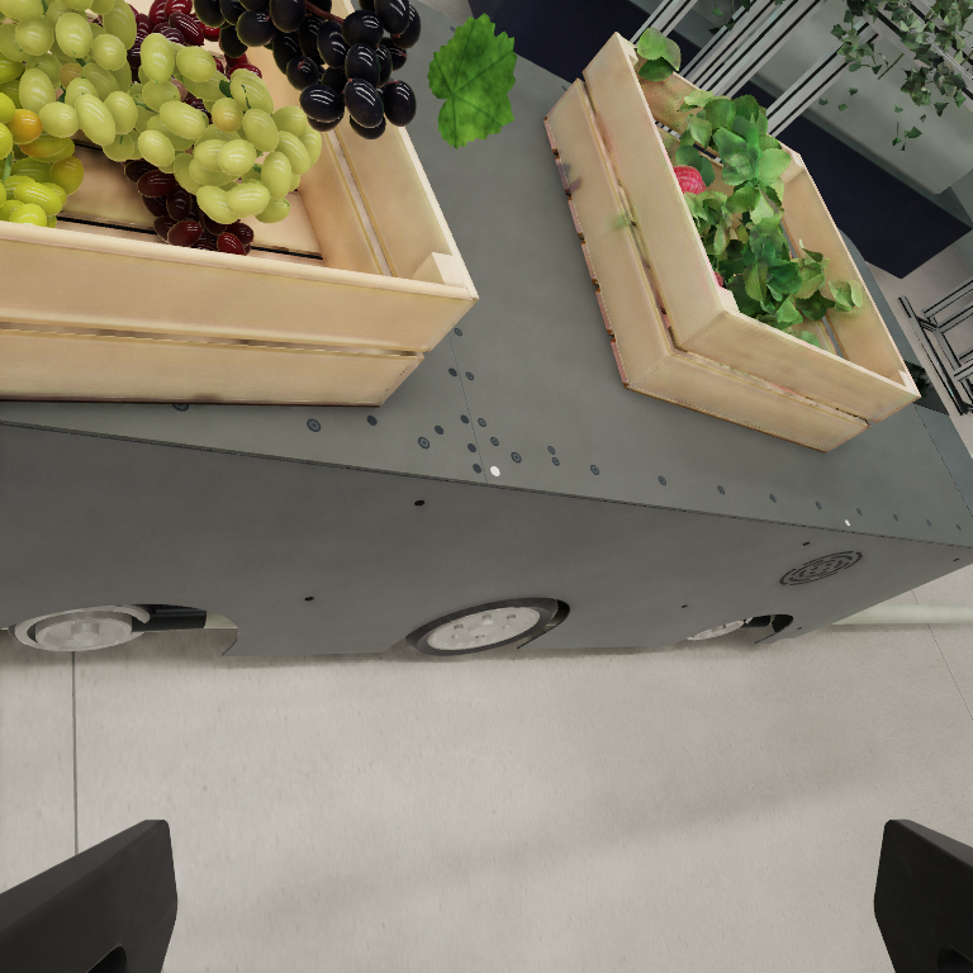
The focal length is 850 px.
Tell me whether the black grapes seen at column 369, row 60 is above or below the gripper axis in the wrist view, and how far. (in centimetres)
Up by 16.9cm.

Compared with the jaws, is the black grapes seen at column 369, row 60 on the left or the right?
Left.

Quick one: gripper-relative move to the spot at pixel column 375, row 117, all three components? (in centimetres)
Left by 6.3cm; up by 14.2cm; forward by 38.7cm.

